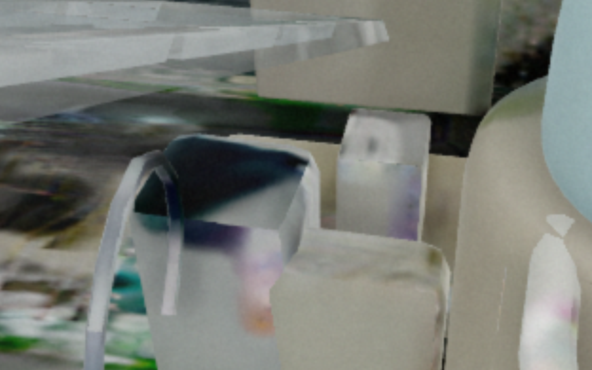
Order the spot at pixel x=558, y=126 and the spot at pixel x=391, y=198 by distance to the camera: which is closest? the spot at pixel x=558, y=126
Order the container at x=202, y=224 and the spot at pixel x=469, y=59 by distance to the camera: which is closest? the container at x=202, y=224
How far away does the small whitish block at x=389, y=205 sit from the point where this was shot? 26.4cm
Let me know the depth of the spot at pixel x=158, y=213. 23.6cm
